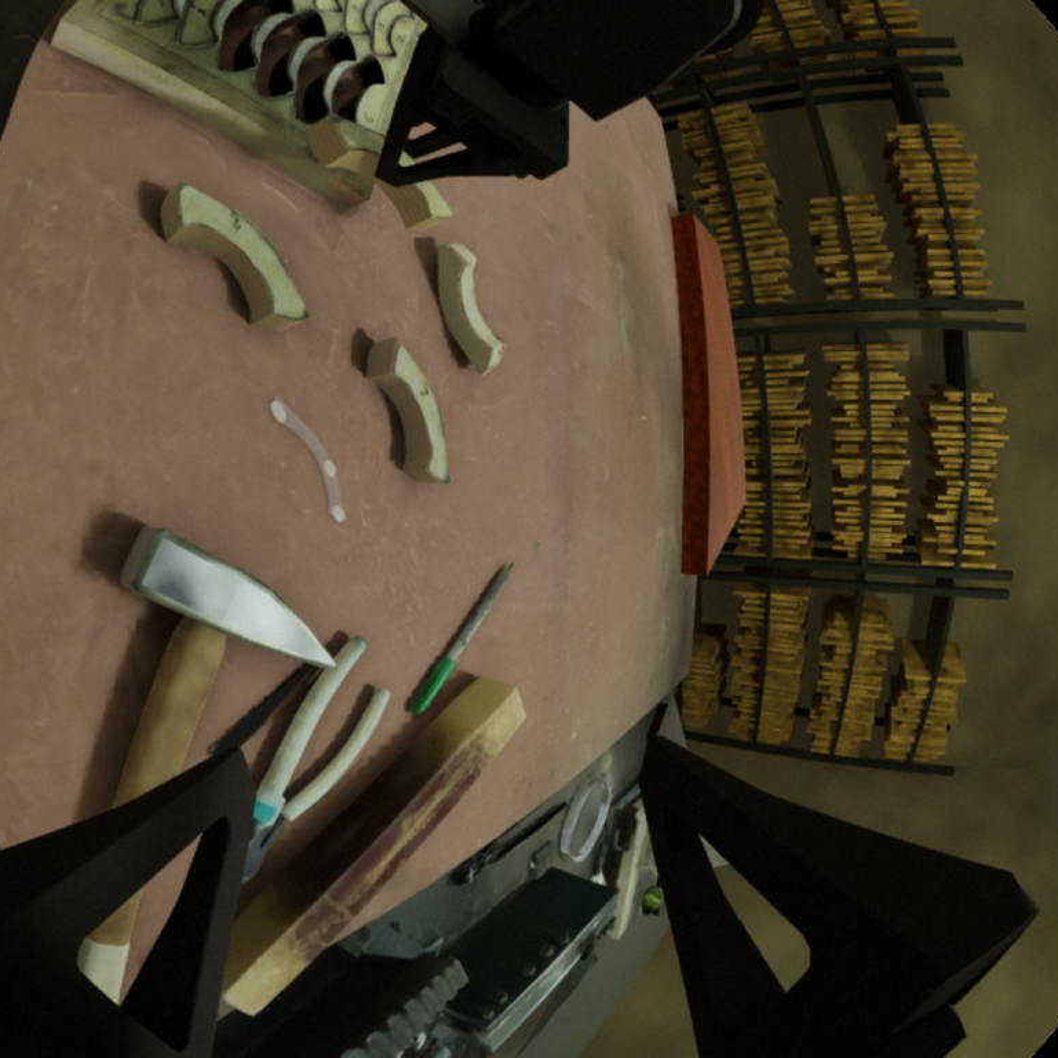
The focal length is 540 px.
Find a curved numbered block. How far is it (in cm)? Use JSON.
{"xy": [386, 353], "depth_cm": 29.6}
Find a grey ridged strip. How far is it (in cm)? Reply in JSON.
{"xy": [382, 1003], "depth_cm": 28.4}
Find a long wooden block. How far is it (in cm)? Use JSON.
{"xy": [306, 897], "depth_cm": 24.0}
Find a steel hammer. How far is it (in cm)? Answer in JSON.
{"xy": [222, 599], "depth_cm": 21.4}
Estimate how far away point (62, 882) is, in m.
0.041
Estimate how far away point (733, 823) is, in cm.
6.1
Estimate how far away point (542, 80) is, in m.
0.154
